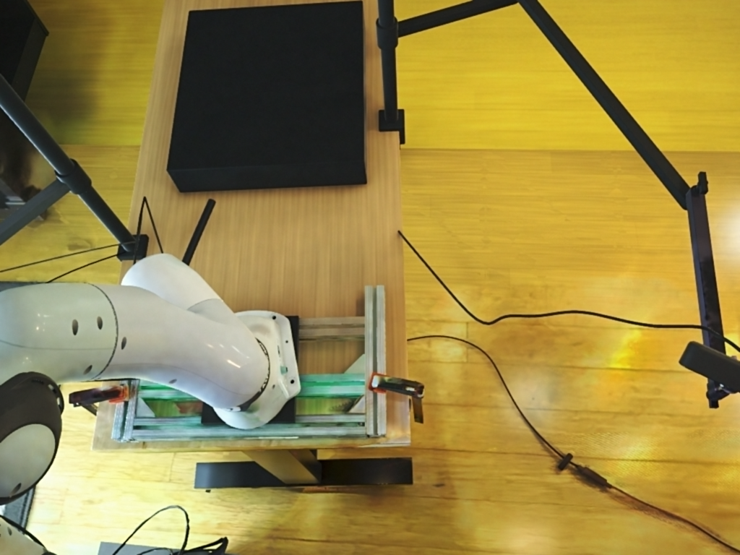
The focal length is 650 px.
> Checking: how far is the black flat box at pixel (x=238, y=120) from the spot at (x=360, y=214) in m? A rough figure will do. Answer in JSON.
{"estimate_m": 0.3}
> How far apart, point to point, are the spot at (x=394, y=246) and the spot at (x=140, y=214) in m? A rough figure will do. Answer in JSON.
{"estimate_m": 0.5}
> Please report the distance between the lens and the black flat box at pixel (x=238, y=120). Report lengths in m. A rough figure will do. Answer in JSON.
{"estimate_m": 1.4}
> Estimate how far from the lens the spot at (x=313, y=407) is. Report lengths in m. A rough figure will do. Answer in JSON.
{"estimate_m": 1.2}
> Could you work out the distance between the spot at (x=313, y=407) and the spot at (x=333, y=141) in m? A rough figure will do. Answer in JSON.
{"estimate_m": 0.6}
> How far does the camera sit from the spot at (x=360, y=214) in m? A rough figure will do. Answer in JSON.
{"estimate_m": 1.4}
> Need depth of the spot at (x=140, y=214) from the camera. Report lengths in m. A rough figure will do. Answer in JSON.
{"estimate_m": 1.3}
